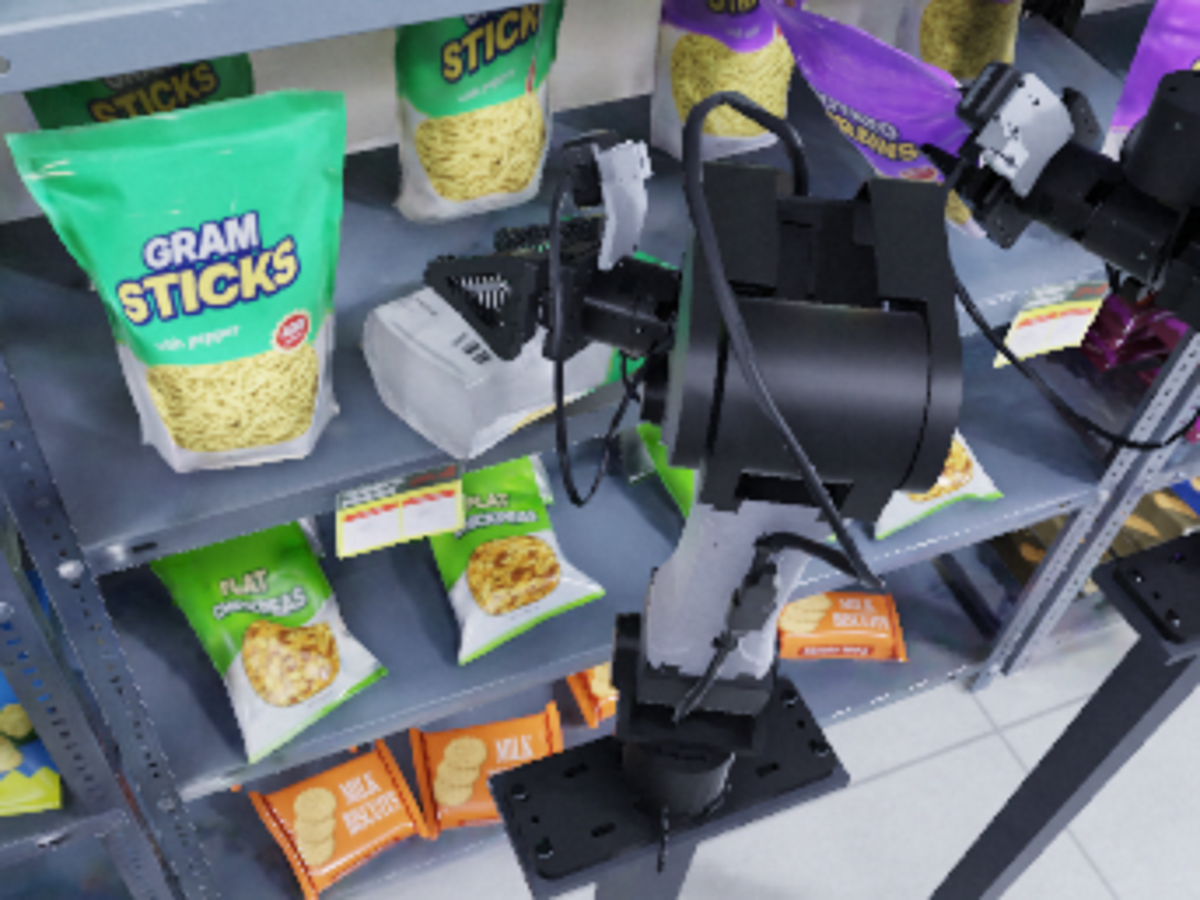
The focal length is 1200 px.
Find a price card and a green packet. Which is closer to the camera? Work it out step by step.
Price card: pixel (435, 499), depth ~ 93.8 cm
Green packet: pixel (236, 288), depth ~ 77.1 cm
Depths: 77.1 < 93.8
Answer: green packet
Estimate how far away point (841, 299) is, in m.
0.462
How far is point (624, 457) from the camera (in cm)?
137.2
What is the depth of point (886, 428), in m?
0.396
